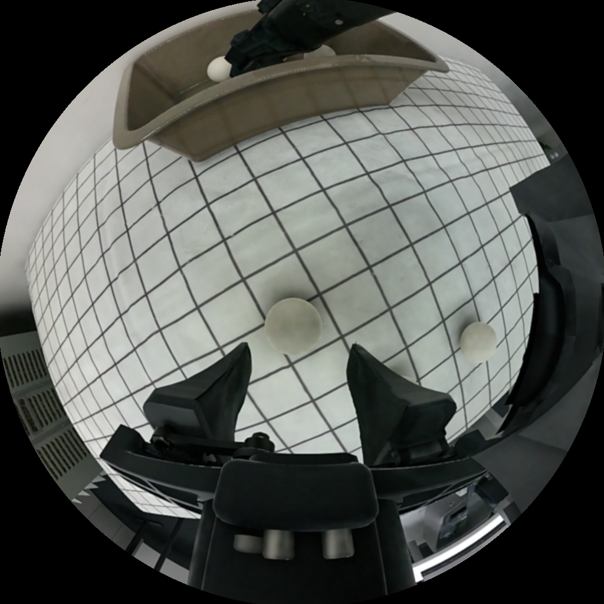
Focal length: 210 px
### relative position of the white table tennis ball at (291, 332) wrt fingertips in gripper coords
6 millimeters to the left / 10 millimeters up / 9 millimeters forward.

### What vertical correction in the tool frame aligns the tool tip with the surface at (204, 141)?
154 millimeters up.

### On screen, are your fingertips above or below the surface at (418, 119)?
Below.

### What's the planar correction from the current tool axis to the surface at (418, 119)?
141 millimeters to the right / 225 millimeters up.

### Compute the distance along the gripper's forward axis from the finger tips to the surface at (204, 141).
~61 millimeters.

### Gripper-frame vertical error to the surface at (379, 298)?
16 millimeters up.

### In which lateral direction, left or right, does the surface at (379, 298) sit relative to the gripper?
Right.

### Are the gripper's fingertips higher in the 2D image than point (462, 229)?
No.

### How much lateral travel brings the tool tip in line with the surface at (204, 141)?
81 millimeters to the left.

